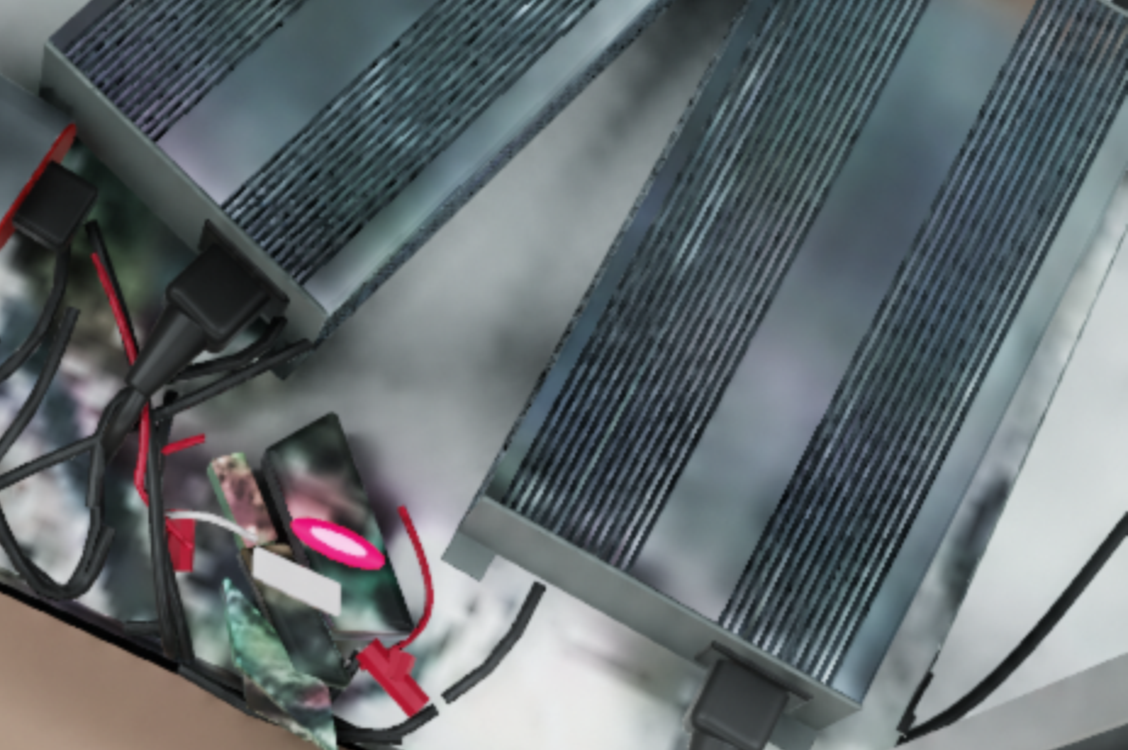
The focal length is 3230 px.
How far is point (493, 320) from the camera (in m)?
0.991
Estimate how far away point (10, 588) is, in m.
0.987
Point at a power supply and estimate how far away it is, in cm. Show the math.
Pixel: (673, 439)
Edge pixels: (609, 246), (986, 450)
Size in the image = sqrt((986 - 609)^2 + (450 - 246)^2) = 429 px
Physical size: about 12.7 cm
Distance from the camera = focal length * physical size / size in the image = 3230 * 12.7 / 429 = 95.6 cm
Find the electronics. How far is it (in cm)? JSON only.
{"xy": [344, 588], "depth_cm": 94.4}
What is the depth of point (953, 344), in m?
0.961
